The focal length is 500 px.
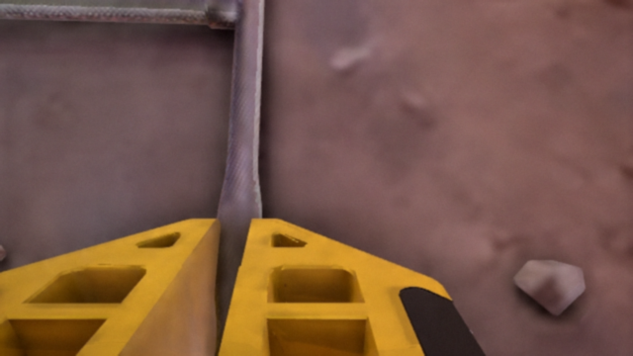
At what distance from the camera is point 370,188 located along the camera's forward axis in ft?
0.336

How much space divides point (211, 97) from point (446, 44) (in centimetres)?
5.4

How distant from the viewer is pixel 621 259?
9.9 cm

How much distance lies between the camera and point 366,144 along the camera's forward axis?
0.345 feet

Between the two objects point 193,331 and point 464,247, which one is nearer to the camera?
point 193,331

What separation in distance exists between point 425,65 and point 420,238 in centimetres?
3.8

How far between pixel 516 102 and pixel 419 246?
39 millimetres

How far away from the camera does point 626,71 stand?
4.46 inches

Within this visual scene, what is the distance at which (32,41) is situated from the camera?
109mm

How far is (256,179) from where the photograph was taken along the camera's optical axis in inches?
3.61

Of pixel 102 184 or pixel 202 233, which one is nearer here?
pixel 202 233

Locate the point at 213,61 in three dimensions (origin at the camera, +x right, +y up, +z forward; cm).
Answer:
(-2.2, 2.5, 10.8)

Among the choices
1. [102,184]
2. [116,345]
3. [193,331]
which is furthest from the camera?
[102,184]

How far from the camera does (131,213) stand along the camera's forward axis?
9.6 cm

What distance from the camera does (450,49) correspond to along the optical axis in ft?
0.367

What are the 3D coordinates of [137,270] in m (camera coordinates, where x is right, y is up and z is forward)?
(-0.024, -0.012, 0.066)

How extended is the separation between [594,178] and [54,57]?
4.63 inches
